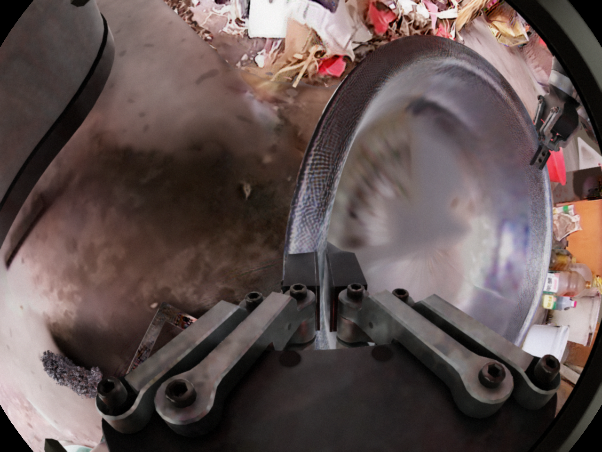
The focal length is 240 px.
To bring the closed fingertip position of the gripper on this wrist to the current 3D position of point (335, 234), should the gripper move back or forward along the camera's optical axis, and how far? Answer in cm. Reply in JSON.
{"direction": "forward", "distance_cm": 7.4}

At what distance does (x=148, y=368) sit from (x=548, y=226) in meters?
0.40

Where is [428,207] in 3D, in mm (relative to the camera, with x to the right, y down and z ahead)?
(146, -21, 250)

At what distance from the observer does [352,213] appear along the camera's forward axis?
0.22 metres

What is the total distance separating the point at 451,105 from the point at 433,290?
8.69 inches

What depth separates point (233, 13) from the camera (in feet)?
0.98

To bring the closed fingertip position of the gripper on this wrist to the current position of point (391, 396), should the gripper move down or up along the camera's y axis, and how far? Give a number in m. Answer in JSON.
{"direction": "down", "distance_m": 0.021}

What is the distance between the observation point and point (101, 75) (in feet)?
0.67

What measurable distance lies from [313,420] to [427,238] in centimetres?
26.5

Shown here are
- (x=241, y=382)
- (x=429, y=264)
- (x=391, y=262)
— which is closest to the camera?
(x=241, y=382)

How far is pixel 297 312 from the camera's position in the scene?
0.204ft

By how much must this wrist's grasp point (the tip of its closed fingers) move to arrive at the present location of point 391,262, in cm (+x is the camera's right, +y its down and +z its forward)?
(8.4, 2.8, 9.8)

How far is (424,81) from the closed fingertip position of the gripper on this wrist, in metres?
0.16

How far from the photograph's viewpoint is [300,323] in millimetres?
65

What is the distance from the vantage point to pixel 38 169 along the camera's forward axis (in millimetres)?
178

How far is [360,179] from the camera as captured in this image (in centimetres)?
21.8

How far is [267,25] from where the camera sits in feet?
1.00

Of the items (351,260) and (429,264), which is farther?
(429,264)

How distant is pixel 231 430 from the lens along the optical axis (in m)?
0.03

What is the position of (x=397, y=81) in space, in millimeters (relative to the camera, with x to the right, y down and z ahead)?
(63, -94, 129)

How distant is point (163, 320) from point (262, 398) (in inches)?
11.91

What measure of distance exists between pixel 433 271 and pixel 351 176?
0.16 m

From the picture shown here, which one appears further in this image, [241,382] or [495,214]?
[495,214]

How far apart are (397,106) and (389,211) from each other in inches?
4.14

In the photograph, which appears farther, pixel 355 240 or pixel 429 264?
pixel 429 264

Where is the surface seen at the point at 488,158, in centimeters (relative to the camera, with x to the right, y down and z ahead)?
(25.4, -9.0, 24.8)

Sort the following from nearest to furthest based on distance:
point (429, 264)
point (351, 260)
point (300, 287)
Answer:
point (300, 287)
point (351, 260)
point (429, 264)
